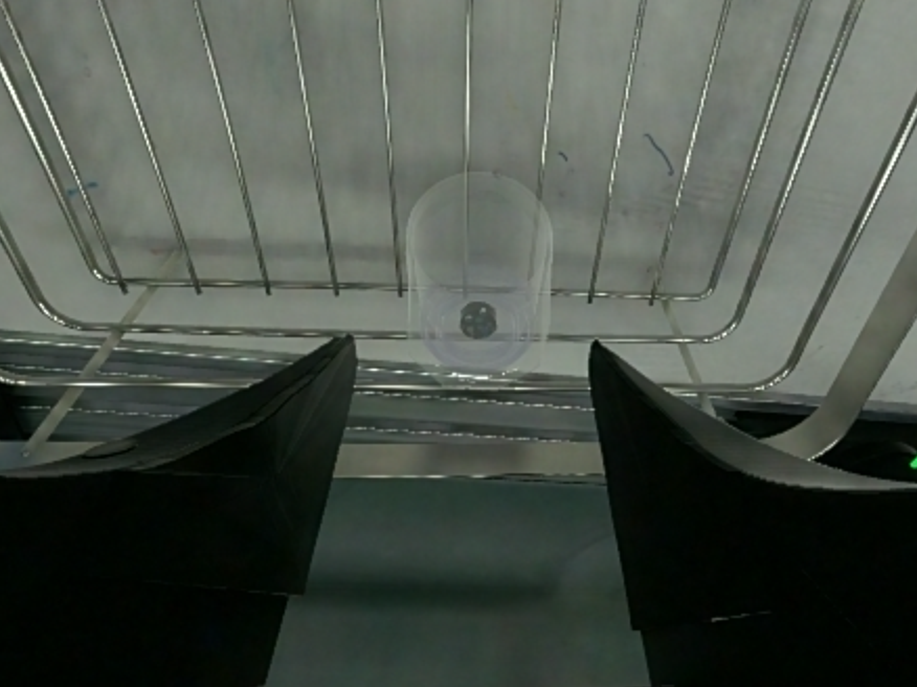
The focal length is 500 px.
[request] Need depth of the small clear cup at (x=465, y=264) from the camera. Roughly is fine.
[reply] 0.15 meters
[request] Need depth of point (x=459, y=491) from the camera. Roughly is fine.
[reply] 0.34 meters
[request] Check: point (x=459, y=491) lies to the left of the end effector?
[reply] Yes
